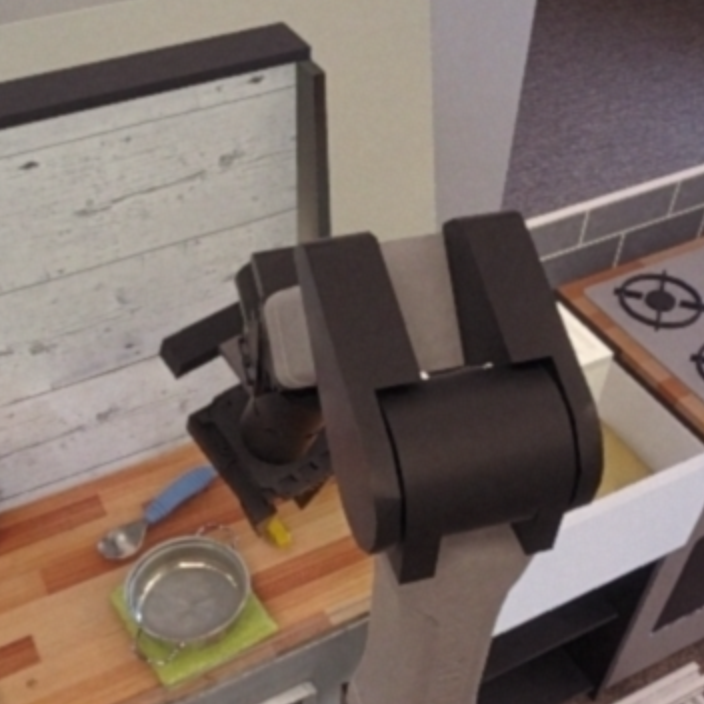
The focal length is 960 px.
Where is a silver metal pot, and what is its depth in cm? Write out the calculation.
Pixel: (179, 607)
Opposite edges: (128, 613), (247, 572)
Span in the image = sqrt((247 - 128)^2 + (613 - 572)^2) = 126 px
Real span: about 9.9 cm
Depth = focal length * real span / span in the image = 960 * 9.9 / 126 = 75.4 cm
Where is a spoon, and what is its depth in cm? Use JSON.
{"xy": [167, 501], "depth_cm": 84.9}
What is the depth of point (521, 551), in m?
0.39
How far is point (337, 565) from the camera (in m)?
0.82
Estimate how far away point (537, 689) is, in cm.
129.8
